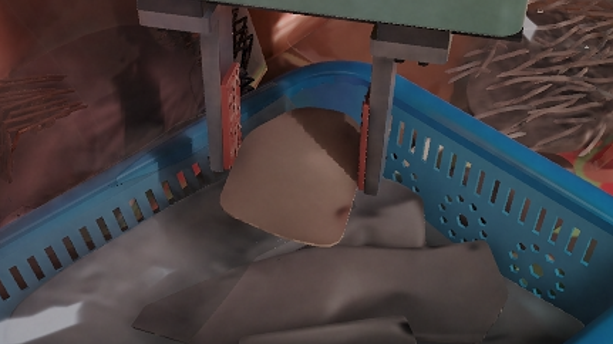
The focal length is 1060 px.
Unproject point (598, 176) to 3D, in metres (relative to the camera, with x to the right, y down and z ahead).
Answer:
(0.138, 0.002, 0.504)

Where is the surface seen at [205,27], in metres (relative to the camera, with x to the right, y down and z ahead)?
(-0.034, -0.049, 0.358)

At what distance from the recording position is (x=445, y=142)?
0.448 metres

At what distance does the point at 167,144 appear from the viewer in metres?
0.462

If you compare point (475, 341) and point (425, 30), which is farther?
point (475, 341)

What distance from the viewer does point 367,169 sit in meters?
0.392

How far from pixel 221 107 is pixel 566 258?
144 millimetres

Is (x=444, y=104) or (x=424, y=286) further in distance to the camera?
(x=444, y=104)

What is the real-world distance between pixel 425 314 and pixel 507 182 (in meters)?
0.063

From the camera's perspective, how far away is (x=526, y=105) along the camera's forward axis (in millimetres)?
509

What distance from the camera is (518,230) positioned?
1.393 ft

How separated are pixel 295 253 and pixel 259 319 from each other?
3.5 cm

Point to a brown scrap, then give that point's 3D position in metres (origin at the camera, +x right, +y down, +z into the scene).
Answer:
(303, 175), at (-0.001, 0.001, 0.404)

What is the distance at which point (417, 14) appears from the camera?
13.16 inches

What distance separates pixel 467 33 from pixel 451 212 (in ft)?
0.416

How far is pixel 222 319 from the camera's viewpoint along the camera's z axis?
0.412 meters

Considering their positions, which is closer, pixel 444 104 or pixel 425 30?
pixel 425 30

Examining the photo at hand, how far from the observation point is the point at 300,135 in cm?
42.3
